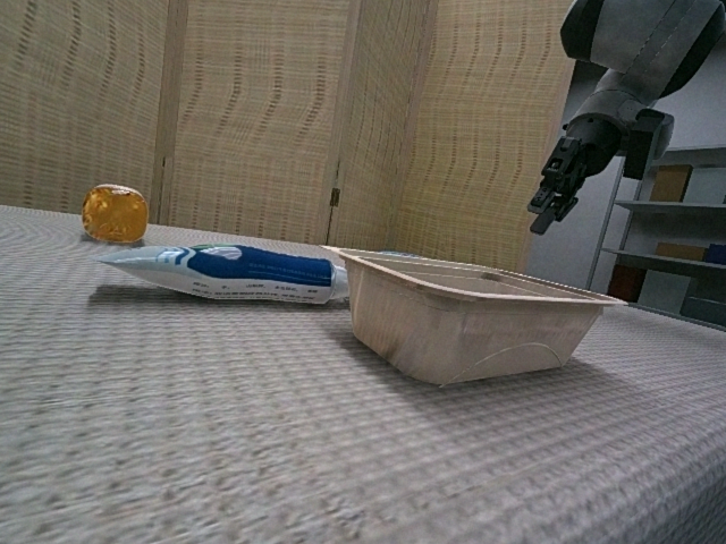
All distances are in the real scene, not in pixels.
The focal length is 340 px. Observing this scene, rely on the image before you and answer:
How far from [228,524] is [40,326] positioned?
5.88 inches

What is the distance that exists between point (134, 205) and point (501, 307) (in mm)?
415

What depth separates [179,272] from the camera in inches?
8.64

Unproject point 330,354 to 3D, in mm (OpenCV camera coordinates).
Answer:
(-18, 46, 191)

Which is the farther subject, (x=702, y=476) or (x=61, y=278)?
(x=61, y=278)

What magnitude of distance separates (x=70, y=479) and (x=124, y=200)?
0.39 metres

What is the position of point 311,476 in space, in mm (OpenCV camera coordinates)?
(-15, 60, 100)

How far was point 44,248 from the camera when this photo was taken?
1.023ft

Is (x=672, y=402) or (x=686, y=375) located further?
(x=686, y=375)

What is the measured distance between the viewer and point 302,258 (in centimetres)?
27.3

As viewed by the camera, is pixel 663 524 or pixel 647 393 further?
pixel 647 393

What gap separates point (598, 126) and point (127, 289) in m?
0.60

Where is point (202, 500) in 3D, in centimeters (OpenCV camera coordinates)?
(-4.1, 5.8, 8.6)

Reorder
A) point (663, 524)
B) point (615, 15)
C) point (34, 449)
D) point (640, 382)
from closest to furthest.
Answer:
1. point (34, 449)
2. point (663, 524)
3. point (640, 382)
4. point (615, 15)

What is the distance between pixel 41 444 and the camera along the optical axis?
0.09 metres

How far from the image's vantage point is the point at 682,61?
1.391ft

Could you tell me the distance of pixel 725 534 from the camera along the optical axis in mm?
203

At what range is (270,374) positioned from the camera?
0.16 metres

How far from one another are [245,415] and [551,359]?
19.6cm

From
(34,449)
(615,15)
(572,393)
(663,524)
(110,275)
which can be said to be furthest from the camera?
(615,15)

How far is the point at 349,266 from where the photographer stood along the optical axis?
21.7 cm

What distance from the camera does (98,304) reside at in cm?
20.2

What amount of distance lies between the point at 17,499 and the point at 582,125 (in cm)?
64.0
